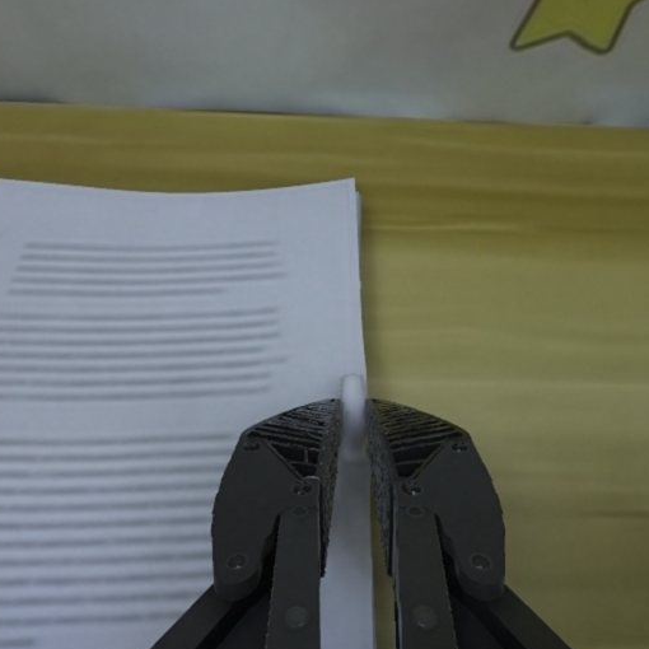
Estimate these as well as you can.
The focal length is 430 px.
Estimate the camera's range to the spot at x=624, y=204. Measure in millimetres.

About 258 millimeters

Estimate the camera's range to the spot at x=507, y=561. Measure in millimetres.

About 191 millimeters

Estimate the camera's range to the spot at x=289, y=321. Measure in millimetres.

About 209 millimeters

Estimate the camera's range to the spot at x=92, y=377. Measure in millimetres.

About 206 millimeters

